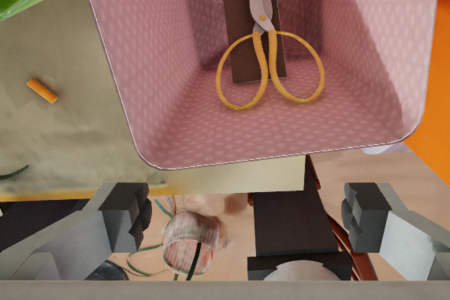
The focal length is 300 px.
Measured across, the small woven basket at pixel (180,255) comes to 23 cm.
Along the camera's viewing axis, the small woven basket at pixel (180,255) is 146 cm out.
